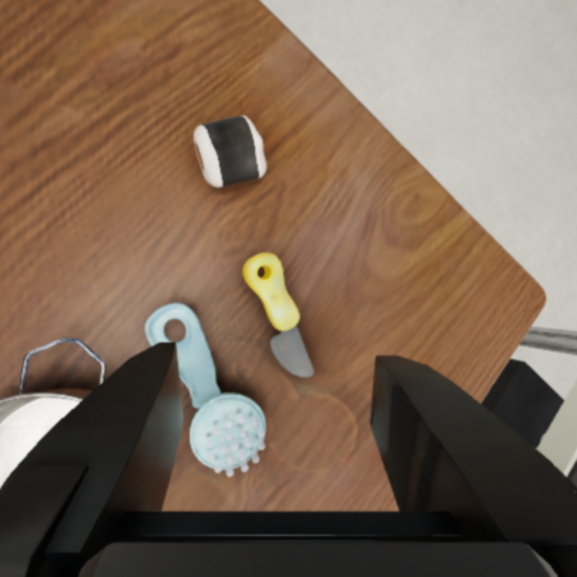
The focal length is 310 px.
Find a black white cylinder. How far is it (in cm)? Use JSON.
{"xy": [230, 157], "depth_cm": 16.3}
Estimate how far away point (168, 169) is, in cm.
18.7
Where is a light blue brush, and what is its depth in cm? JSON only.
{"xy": [212, 434], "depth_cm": 16.5}
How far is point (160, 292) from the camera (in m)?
0.18
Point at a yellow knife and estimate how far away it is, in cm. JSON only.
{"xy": [285, 350], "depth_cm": 18.3}
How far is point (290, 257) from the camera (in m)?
0.20
